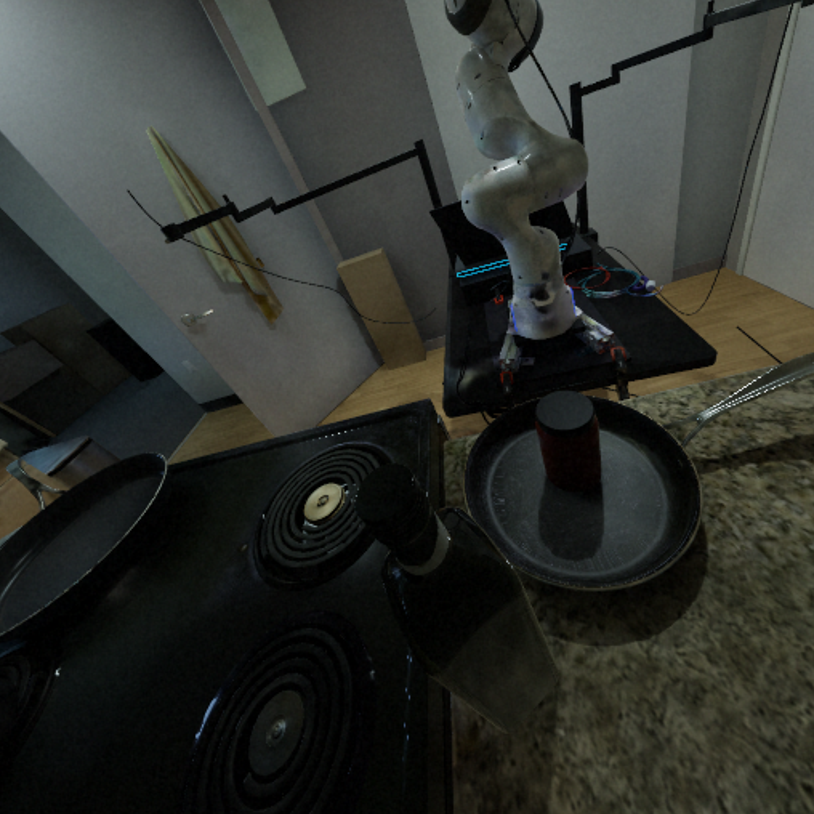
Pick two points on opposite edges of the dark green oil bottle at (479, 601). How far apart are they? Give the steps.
Actual size ≈ 6.9 cm
Edge pixels: (413, 653), (516, 573)
Size in pixels = √((516 - 413)² + (653 - 573)²) = 130 px
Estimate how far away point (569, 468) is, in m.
0.405
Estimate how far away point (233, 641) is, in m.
0.382
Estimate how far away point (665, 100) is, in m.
1.725
